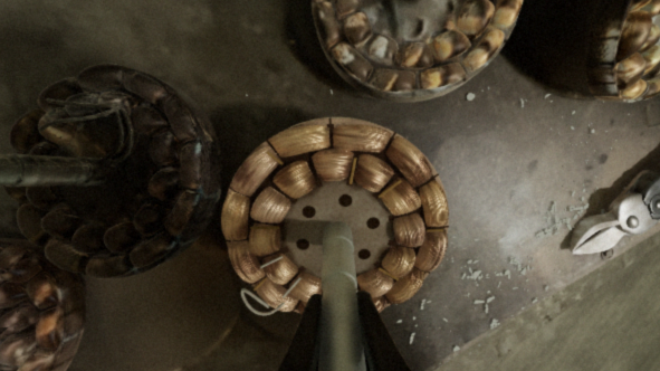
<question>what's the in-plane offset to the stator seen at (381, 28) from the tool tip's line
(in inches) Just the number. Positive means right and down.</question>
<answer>[1.3, -4.7]</answer>
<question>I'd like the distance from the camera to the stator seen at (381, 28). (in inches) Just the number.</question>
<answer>5.9</answer>
